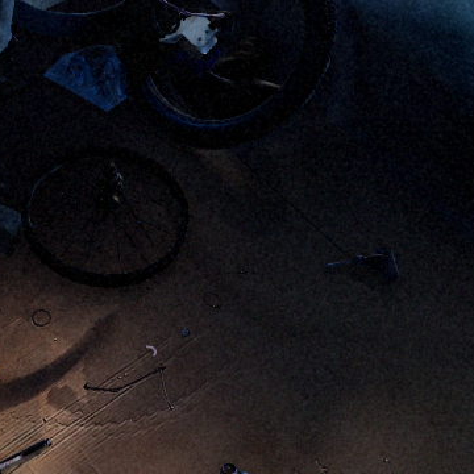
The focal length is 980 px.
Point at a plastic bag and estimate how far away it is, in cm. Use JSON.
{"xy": [86, 79], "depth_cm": 190.3}
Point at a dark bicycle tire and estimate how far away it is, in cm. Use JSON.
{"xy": [146, 94], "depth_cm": 186.5}
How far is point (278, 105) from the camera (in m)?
1.742
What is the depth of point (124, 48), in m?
1.493
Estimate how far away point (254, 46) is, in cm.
201.4
